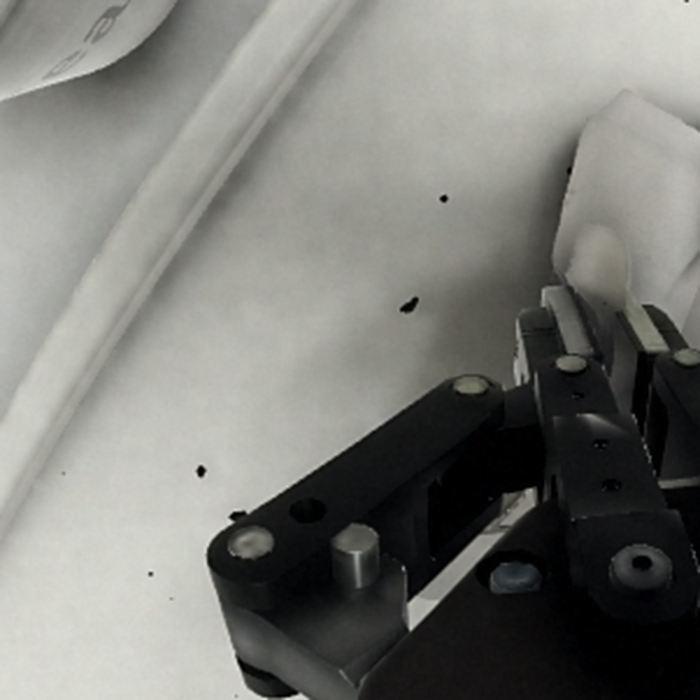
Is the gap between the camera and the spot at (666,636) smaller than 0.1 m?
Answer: yes
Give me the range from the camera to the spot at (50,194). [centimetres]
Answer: 18.2 cm
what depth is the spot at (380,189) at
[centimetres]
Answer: 17.8 cm
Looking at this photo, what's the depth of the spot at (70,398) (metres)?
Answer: 0.179 m
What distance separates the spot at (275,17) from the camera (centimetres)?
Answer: 13.5 cm
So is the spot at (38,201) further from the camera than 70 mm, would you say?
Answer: yes
